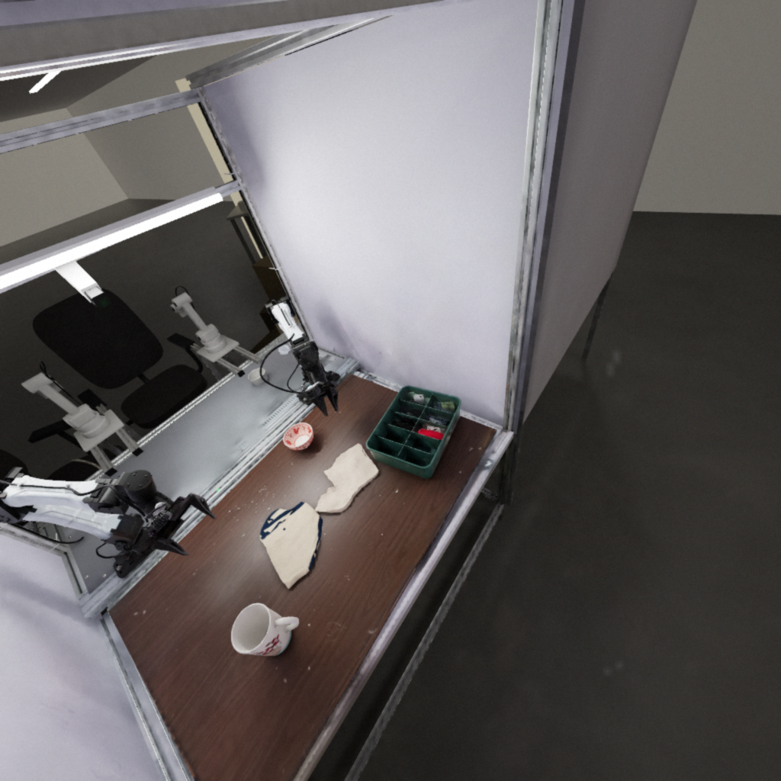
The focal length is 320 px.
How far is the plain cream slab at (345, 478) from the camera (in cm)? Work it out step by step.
True size ≈ 24.2 cm
Edges: (315, 509), (368, 456)
Apparent size = sqrt((368 - 315)^2 + (509 - 456)^2) = 75 px
Depth = focal length * true size / apparent size = 320 * 24.2 / 75 = 103.3 cm
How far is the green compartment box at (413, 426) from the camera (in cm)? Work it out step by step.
True size ≈ 24.3 cm
Edges: (384, 413), (447, 443)
Apparent size = sqrt((447 - 384)^2 + (443 - 413)^2) = 70 px
Depth = focal length * true size / apparent size = 320 * 24.3 / 70 = 111.1 cm
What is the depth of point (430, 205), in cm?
79.7
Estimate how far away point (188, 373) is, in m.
2.237
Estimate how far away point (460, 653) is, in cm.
131.2
